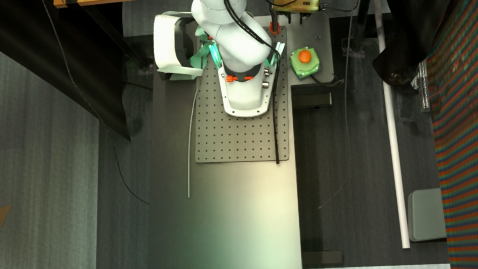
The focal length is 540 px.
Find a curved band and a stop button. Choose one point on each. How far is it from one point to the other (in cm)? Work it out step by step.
Curved band: pixel (165, 34), depth ≈ 164.9 cm
Stop button: pixel (298, 61), depth ≈ 174.1 cm
Difference in the image plane ≈ 42.0 cm
Depth difference = 174.1 − 164.9 = 9.2 cm
Distance = √(difference in the image plane² + depth difference²) = √(42.0² + 9.2²) = 43.0 cm
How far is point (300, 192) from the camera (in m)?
2.55
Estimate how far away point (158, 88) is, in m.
1.85
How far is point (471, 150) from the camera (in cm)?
194.1
